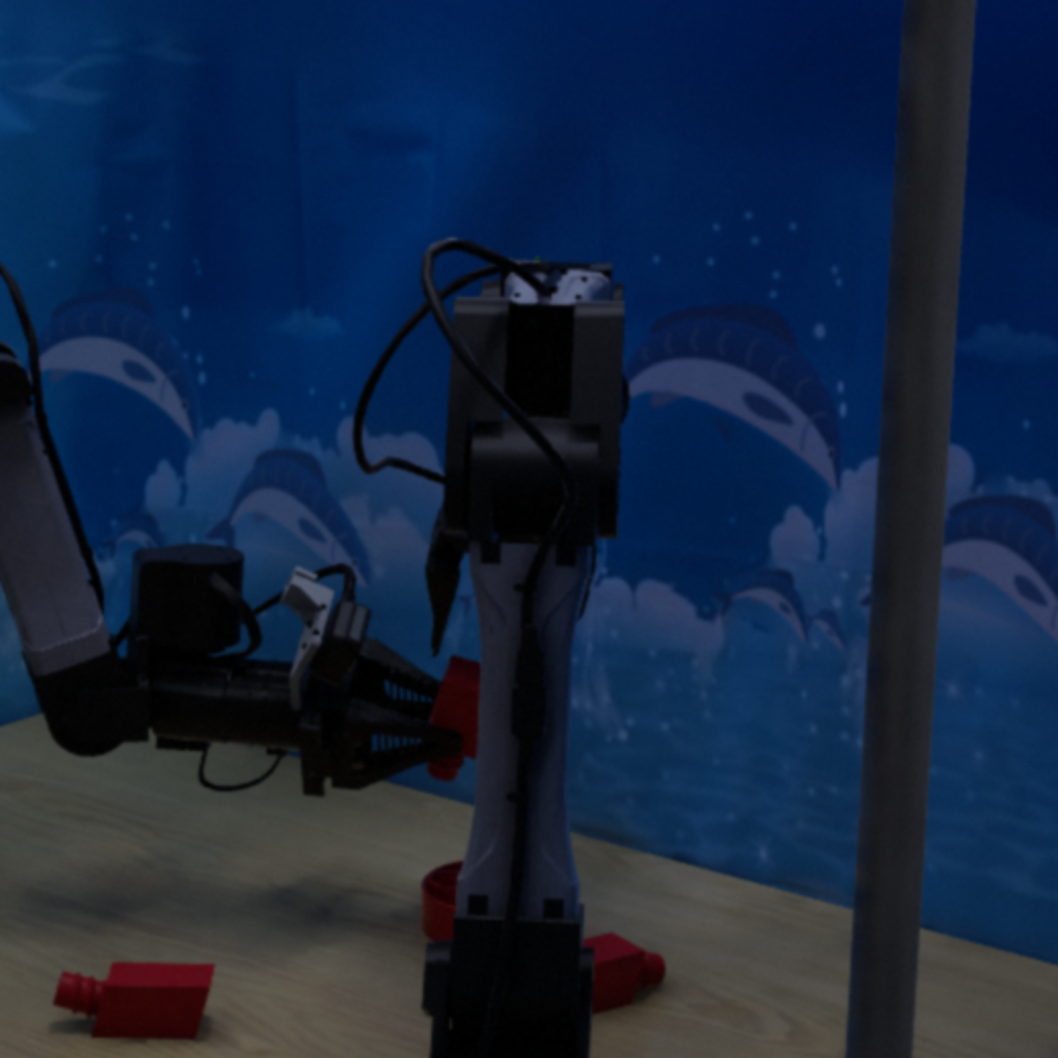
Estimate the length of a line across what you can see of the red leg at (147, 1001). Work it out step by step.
Physical size: about 9.2 cm
Edges: (53, 1001), (204, 1001)
Apparent size = 204 - 53 = 151 px
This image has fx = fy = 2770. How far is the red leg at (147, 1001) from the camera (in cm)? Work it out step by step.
Distance from the camera = focal length * physical size / apparent size = 2770 * 9.2 / 151 = 168.8 cm
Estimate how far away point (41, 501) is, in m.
1.760
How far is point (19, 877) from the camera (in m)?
1.914
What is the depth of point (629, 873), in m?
1.952
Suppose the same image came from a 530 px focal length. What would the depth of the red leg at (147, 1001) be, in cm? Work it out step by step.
Distance from the camera = focal length * physical size / apparent size = 530 * 9.2 / 151 = 32.3 cm
